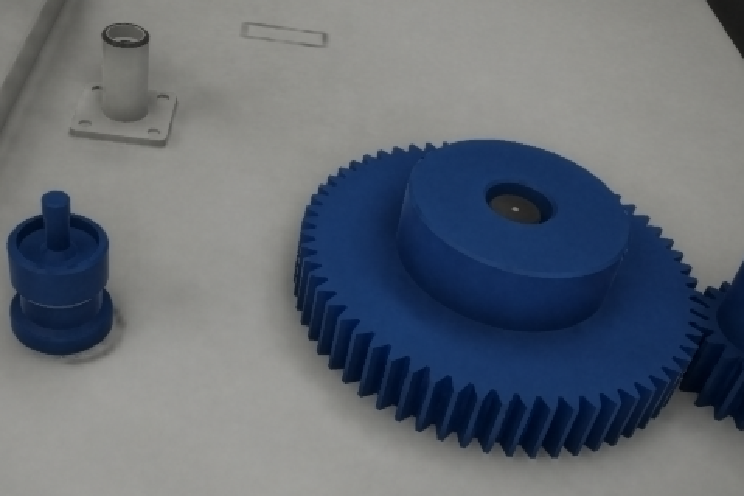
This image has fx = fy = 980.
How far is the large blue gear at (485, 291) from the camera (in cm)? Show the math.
Actual size ≈ 6.0 cm
Edges: (310, 204), (676, 387)
Apparent size = √((676 − 310)² + (387 − 204)²) = 409 px
Distance from the camera = focal length × actual size ÷ apparent size = 980 × 6.0 ÷ 409 = 14.4 cm
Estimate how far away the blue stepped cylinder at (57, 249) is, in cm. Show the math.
Actual size ≈ 2.3 cm
Edges: (55, 191), (63, 354)
Apparent size = √((63 − 55)² + (354 − 191)²) = 163 px
Distance from the camera = focal length × actual size ÷ apparent size = 980 × 2.3 ÷ 163 = 13.8 cm
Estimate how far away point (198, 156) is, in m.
0.178
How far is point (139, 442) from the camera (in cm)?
12.7
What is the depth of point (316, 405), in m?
0.136
